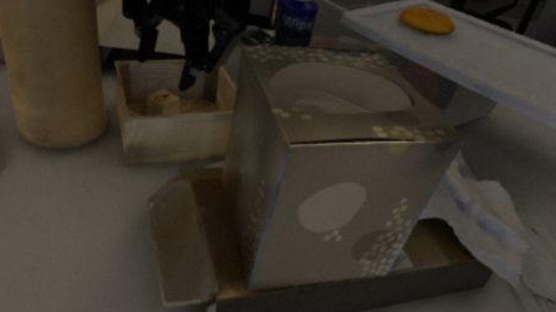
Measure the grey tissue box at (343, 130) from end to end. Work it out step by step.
Physical size ≈ 16.6 cm
Edges: (336, 280), (348, 49)
Apparent size = √((348 − 336)² + (280 − 49)²) = 231 px
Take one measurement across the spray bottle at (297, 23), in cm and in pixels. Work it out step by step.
Physical size ≈ 5.0 cm
Edges: (276, 20), (314, 26)
Apparent size = √((314 − 276)² + (26 − 20)²) = 38 px
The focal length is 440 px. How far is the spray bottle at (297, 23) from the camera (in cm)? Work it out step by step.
Distance from the camera = focal length × physical size ÷ apparent size = 440 × 5.0 ÷ 38 = 57.9 cm
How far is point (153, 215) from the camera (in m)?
0.366
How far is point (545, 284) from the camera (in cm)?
39.8
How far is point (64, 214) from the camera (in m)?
0.401
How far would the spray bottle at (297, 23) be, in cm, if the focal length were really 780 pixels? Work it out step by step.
Distance from the camera = focal length × physical size ÷ apparent size = 780 × 5.0 ÷ 38 = 102.6 cm
